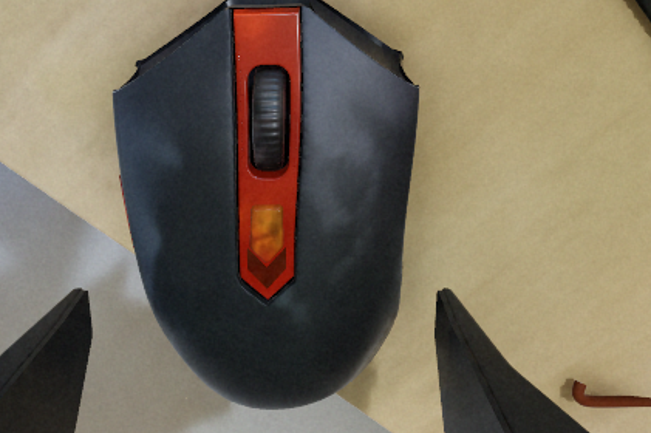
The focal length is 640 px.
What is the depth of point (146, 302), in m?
0.651
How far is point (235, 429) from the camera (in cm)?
62.8
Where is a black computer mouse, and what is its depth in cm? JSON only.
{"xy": [220, 121], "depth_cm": 12.7}
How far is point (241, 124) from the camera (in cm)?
12.7
